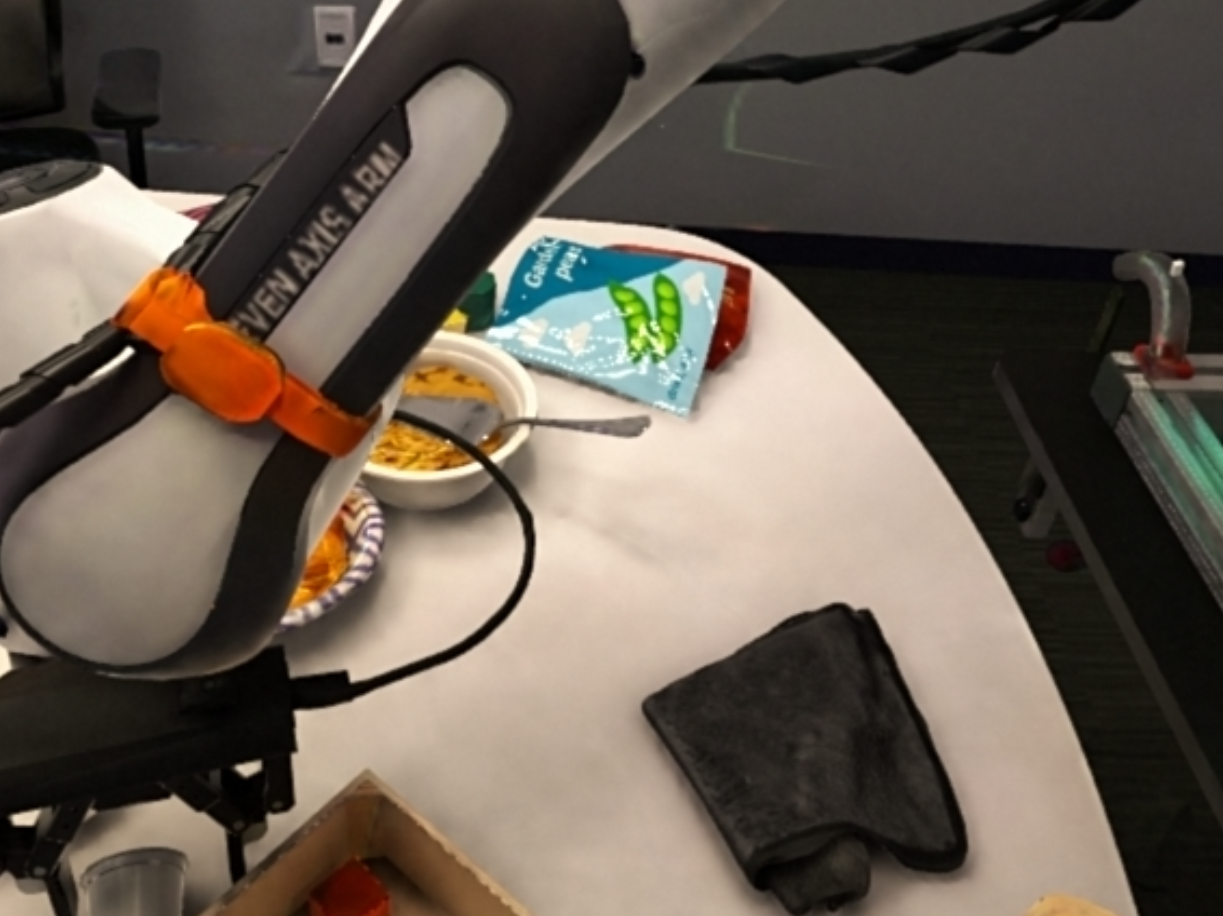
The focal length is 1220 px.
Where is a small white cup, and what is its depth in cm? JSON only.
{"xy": [126, 891], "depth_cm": 57.2}
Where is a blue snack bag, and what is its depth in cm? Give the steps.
Position in the image: (560, 303)
Opposite edges: (510, 277), (708, 343)
Size in the image = √((708 − 510)² + (343 − 277)²) = 209 px
Physical size ≈ 17.4 cm
Distance from the camera = focal length × physical size ÷ size in the image = 1220 × 17.4 ÷ 209 = 101.6 cm
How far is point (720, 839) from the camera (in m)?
0.66
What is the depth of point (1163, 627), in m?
0.69
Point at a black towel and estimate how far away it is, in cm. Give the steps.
Position in the image: (824, 770)
Opposite edges: (747, 644), (870, 876)
Size in the image = √((870 − 747)² + (876 − 644)²) = 263 px
Physical size ≈ 14.6 cm
Distance from the camera = focal length × physical size ÷ size in the image = 1220 × 14.6 ÷ 263 = 67.7 cm
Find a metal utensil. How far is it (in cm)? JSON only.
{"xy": [480, 424], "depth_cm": 84.7}
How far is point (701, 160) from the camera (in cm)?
233.8
